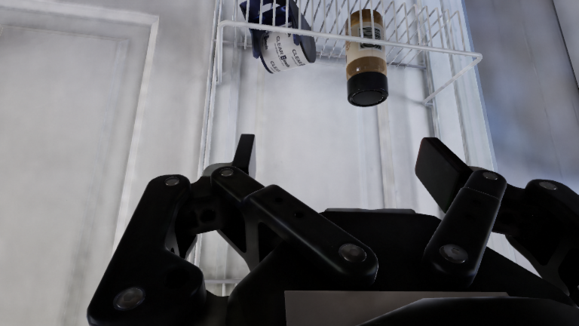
What's the camera's distance to the spot at pixel x=31, y=170?
1: 13.4 inches
2: 3.9 inches
3: 2.1 inches
4: 7.2 inches
1: 13.4 inches
Ranking the spot at pixel x=553, y=57 and the spot at pixel x=36, y=50 by distance from the camera, which comes out farther?
1: the spot at pixel x=36, y=50
2: the spot at pixel x=553, y=57
2: the spot at pixel x=553, y=57
How far apart, point to point, are the spot at pixel x=431, y=1 and the spot at pixel x=384, y=105?
1: 39.3 inches
2: 8.8 inches
3: 18.5 inches
4: 4.1 inches
2: 8.8 inches
Is it more than 3 inches from the camera to the spot at pixel x=443, y=206?
1: Yes
2: No
1: Yes
